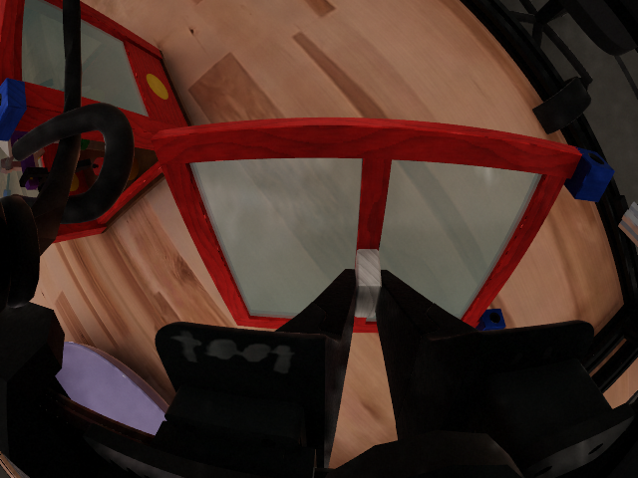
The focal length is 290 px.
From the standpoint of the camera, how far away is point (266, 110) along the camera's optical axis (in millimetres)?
200

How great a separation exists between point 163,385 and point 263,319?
8.00 inches

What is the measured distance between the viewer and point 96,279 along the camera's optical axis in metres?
0.245

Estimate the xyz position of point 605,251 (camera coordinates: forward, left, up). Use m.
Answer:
(0.178, -0.264, -0.011)

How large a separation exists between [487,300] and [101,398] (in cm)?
43.6

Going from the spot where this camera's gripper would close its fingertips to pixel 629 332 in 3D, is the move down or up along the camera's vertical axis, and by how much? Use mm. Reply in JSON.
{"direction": "down", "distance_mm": 71}

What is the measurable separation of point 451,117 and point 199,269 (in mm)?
227

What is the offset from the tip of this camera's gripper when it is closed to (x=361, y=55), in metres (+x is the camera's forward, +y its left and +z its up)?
(0.072, -0.013, 0.153)

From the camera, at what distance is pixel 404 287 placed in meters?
0.090

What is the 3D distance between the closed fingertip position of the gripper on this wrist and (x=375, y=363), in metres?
0.137

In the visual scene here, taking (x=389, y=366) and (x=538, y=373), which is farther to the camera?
(x=389, y=366)

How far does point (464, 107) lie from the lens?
0.597 ft

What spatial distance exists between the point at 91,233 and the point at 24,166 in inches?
4.61

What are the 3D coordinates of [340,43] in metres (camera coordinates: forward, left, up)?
(0.186, -0.016, 0.147)

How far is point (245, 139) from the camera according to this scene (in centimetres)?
7.5

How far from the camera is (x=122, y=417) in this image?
269 millimetres

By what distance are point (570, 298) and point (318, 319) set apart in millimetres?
257

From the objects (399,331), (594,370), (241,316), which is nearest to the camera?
(399,331)

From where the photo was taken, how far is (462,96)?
18.1cm

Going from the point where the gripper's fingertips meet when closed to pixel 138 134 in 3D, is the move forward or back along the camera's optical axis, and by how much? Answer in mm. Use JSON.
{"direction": "forward", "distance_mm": 20}

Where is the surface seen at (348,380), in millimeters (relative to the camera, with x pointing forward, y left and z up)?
(224, -24, -118)

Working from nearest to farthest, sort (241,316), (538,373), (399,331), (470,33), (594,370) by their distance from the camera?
1. (538,373)
2. (399,331)
3. (241,316)
4. (470,33)
5. (594,370)

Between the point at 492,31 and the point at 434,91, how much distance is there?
82 mm

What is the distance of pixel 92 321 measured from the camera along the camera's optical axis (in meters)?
0.255

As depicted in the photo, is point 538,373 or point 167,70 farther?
point 167,70

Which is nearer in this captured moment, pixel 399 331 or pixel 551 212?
pixel 399 331

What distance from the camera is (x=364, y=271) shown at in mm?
97
